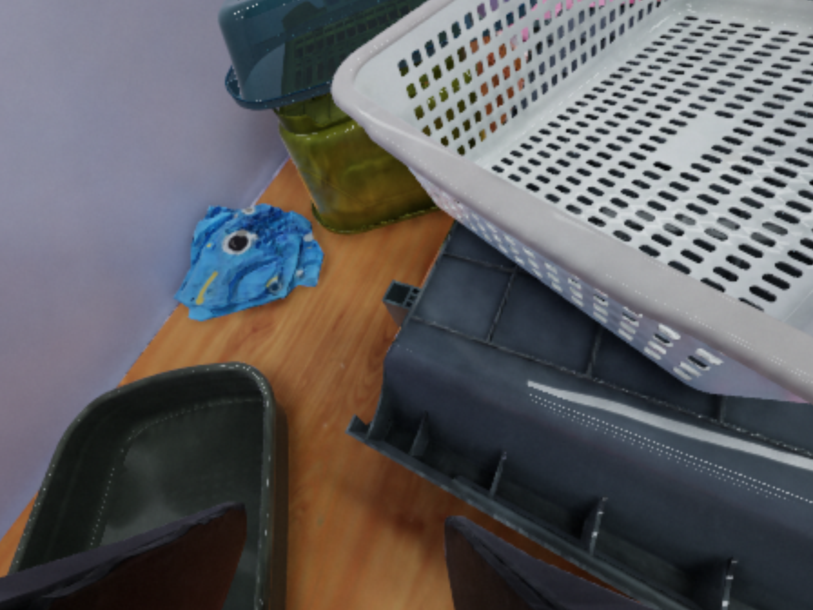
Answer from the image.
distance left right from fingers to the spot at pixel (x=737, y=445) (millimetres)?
About 158 mm to the right.
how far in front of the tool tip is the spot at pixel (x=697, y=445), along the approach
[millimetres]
That'd be 47 mm.
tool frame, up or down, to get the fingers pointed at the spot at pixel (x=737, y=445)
Go down.
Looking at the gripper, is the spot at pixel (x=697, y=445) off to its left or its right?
Easy: right.
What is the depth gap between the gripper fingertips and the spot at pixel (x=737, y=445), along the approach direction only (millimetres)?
45 mm or so.
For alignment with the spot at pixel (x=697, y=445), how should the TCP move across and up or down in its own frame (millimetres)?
You'd move 145 mm to the right and 24 mm down.
